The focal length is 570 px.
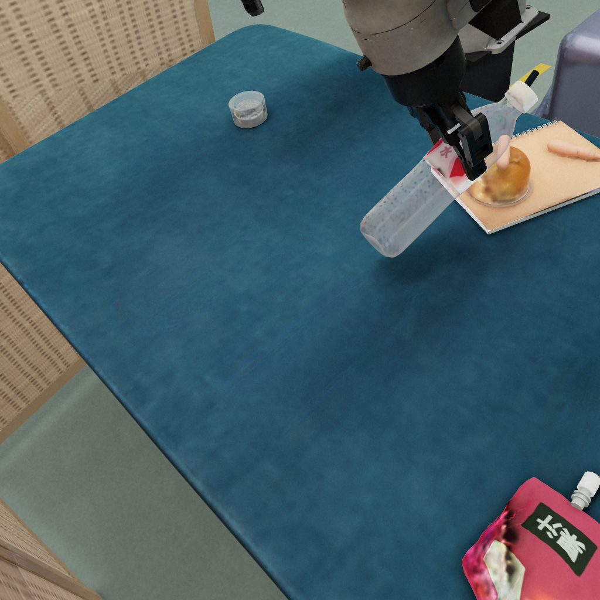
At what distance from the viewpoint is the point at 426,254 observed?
72.5 cm

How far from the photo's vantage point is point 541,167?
782mm

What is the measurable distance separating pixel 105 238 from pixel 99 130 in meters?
0.30

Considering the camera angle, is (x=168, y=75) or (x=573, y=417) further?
(x=168, y=75)

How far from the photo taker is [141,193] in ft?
2.96

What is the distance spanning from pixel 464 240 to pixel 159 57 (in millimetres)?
838

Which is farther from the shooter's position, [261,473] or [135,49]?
[135,49]

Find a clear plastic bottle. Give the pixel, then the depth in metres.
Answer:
(517, 91), 0.606 metres

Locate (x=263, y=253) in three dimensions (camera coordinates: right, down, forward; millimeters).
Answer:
(-48, -63, 772)

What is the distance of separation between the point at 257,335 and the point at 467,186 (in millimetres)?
294

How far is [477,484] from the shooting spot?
53.2 centimetres

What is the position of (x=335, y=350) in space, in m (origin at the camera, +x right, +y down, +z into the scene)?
(0.040, 0.058, 0.653)

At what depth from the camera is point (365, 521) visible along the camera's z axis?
527 mm

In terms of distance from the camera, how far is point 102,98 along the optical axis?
1.21 m

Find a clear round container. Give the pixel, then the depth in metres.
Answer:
[258,119], 0.962 metres

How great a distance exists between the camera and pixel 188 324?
71.3 cm

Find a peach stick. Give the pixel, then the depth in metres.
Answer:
(566, 149), 0.780 metres

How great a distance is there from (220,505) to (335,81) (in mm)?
762

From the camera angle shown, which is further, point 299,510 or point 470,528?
point 299,510

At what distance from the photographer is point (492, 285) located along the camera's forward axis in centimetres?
67.7
